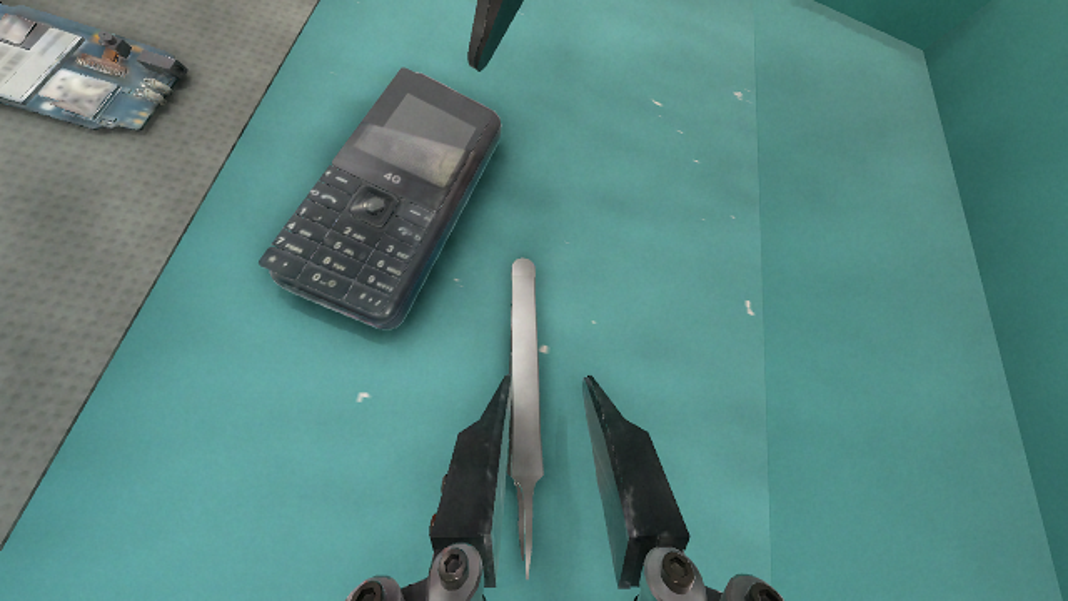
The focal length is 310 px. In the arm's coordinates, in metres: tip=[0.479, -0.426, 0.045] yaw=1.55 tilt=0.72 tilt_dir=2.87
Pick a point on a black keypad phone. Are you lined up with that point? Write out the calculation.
Black keypad phone: at (394, 227)
Spot straight below the gripper: (537, 379)
Offset right in the image ≈ -0.065 m
Offset up in the image ≈ 0.065 m
Image right, in the arm's axes = (cos(yaw), sin(yaw)) = (cos(1.55), sin(1.55)) = (0.021, 1.000)
Image up, in the arm's axes = (-sin(yaw), cos(yaw)) = (-1.000, 0.021)
Move = offset right · image right + offset up · image up = -0.065 · (0.021, 1.000) + 0.065 · (-1.000, 0.021) = (-0.066, -0.064) m
Target = tip + move = (0.479, -0.426) + (-0.066, -0.064) = (0.413, -0.490) m
Length of the move = √((-0.066)² + (-0.064)²) = 0.092 m
Lined up (within 0.02 m)? 0.092 ≥ 0.02, so no
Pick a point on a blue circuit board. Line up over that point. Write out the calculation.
Blue circuit board: at (52, 82)
Spot straight below the gripper: (537, 379)
Offset right in the image ≈ -0.210 m
Offset up in the image ≈ 0.123 m
Image right, in the arm's axes = (cos(yaw), sin(yaw)) = (cos(1.55), sin(1.55)) = (0.021, 1.000)
Image up, in the arm's axes = (-sin(yaw), cos(yaw)) = (-1.000, 0.021)
Move = offset right · image right + offset up · image up = -0.210 · (0.021, 1.000) + 0.123 · (-1.000, 0.021) = (-0.127, -0.207) m
Target = tip + move = (0.479, -0.426) + (-0.127, -0.207) = (0.352, -0.633) m
Length of the move = √((-0.127)² + (-0.207)²) = 0.243 m
Lined up before moving (within 0.02 m)? 0.243 ≥ 0.02, so no
